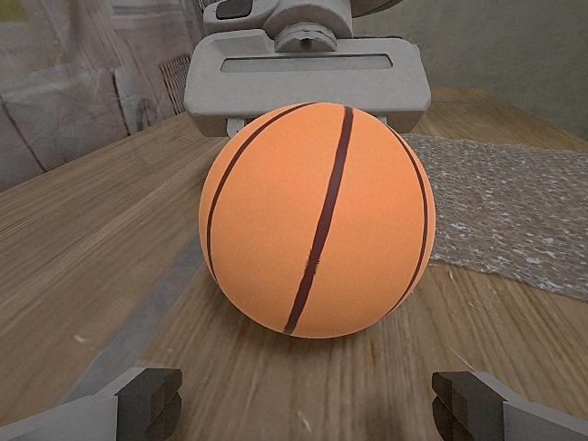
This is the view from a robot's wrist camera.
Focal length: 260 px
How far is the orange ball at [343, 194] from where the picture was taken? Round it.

3 inches

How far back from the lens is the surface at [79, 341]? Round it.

6 inches

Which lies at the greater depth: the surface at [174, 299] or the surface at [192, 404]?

The surface at [174, 299]

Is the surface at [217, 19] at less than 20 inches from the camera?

Yes

